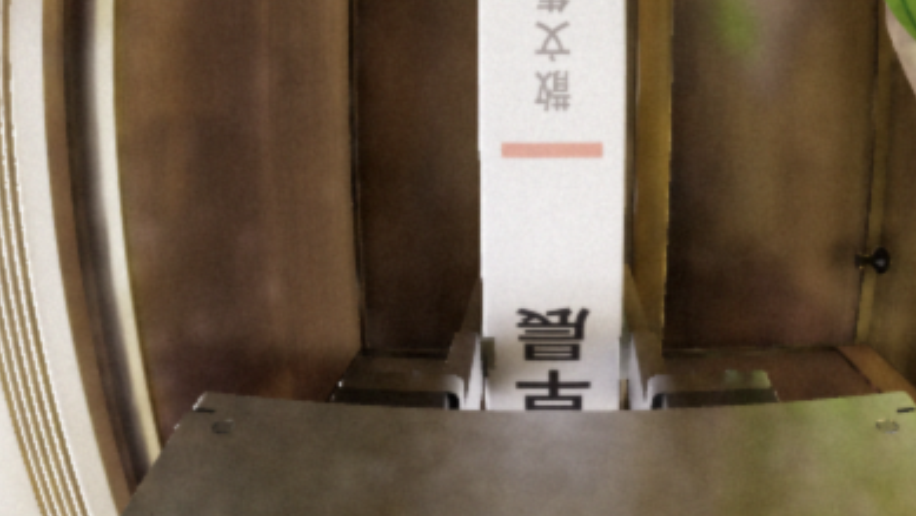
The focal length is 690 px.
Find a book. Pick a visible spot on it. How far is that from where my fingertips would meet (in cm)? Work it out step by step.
Where the fingertips would meet: at (554, 282), depth ≈ 21.5 cm
Book: at (575, 64), depth ≈ 16.7 cm
Forward = object depth − fingertip depth = 16.7 − 21.5 = -4.8 cm
Right of the fingertips ≈ 0.5 cm
Down from the fingertips ≈ -6.0 cm
Straight-line distance = √(forward² + right² + down²) = √((-4.8)² + 0.5² + (-6.0)²) = 7.7 cm
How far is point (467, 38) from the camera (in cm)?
55.9
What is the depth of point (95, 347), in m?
0.25
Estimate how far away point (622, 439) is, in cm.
11.7
